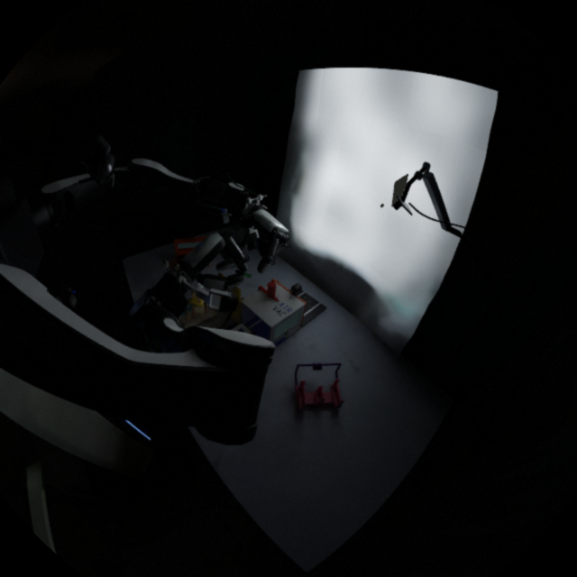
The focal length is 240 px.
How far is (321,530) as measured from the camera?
1.000ft

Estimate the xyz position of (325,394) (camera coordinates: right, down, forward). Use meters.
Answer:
(0.091, 0.257, 0.547)

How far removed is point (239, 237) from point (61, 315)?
1.589 feet

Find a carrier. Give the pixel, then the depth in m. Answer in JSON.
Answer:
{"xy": [315, 398], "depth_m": 0.535}

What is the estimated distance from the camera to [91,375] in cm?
11.7

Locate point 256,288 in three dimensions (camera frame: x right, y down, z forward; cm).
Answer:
(-11.1, -0.2, 83.6)

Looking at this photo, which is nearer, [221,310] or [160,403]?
[160,403]

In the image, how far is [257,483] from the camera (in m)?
0.377

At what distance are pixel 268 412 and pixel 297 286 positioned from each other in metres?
0.337

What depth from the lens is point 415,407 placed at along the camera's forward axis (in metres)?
0.542

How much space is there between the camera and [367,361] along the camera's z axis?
25.59 inches

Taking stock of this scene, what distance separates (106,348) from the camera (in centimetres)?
12.9

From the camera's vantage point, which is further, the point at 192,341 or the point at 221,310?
the point at 221,310

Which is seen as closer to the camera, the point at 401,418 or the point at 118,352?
the point at 118,352

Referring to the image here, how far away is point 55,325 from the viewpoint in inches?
4.55

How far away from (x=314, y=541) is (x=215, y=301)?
0.711 meters

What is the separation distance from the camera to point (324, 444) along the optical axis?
46.1 centimetres

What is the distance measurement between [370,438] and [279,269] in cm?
67.0
